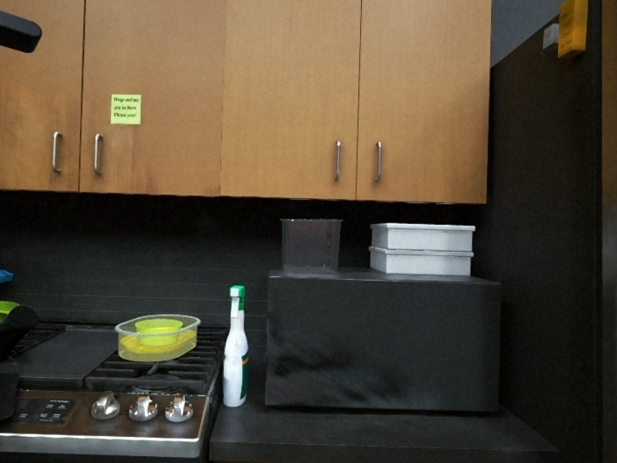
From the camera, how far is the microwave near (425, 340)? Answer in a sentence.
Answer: Seen from the camera, the microwave near (425, 340) lies at a depth of 1.18 m.
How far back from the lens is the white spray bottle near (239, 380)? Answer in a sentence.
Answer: From where the picture was taken, the white spray bottle near (239, 380) is about 1.18 m away.
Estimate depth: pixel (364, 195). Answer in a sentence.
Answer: The camera is separated from pixel (364, 195) by 1.32 m.
